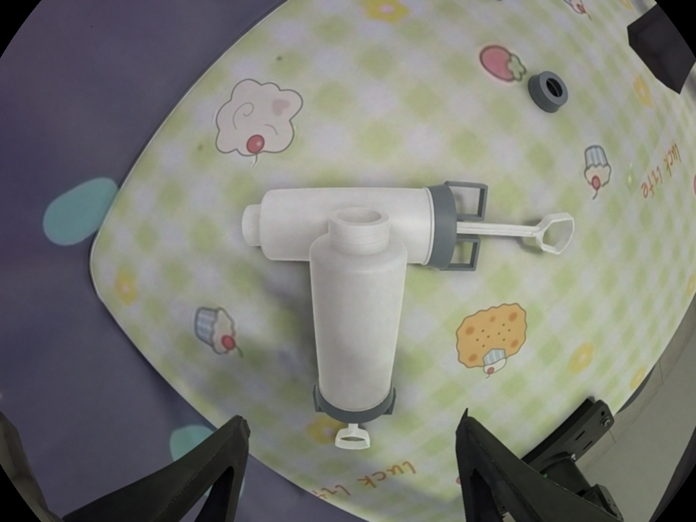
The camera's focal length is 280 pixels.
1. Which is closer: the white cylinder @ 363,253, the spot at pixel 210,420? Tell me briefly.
The white cylinder @ 363,253, I think.
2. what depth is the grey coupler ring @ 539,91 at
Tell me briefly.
Close to 15.1 centimetres.
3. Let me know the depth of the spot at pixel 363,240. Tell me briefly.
Roughly 10.8 centimetres from the viewpoint.
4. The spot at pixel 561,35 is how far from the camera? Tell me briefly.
14.5 centimetres.
